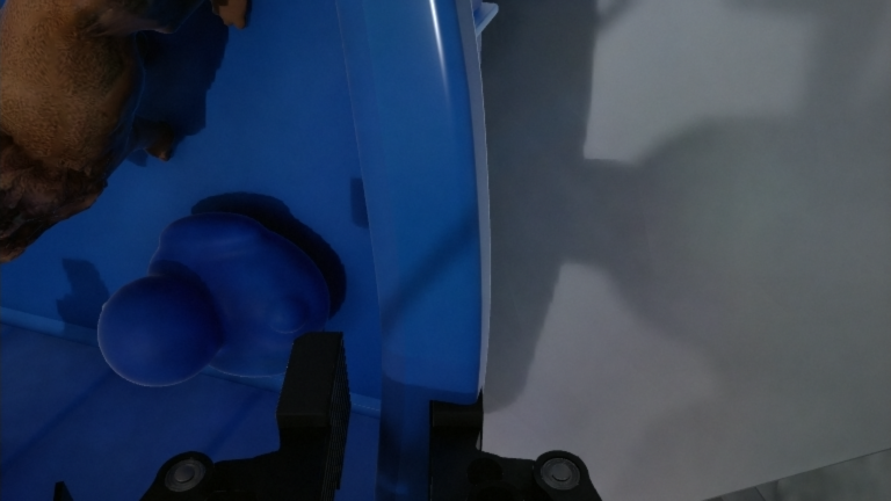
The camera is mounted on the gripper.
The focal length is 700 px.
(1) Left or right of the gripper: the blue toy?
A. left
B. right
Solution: A
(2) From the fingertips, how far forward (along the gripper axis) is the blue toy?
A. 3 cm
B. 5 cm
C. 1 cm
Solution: B
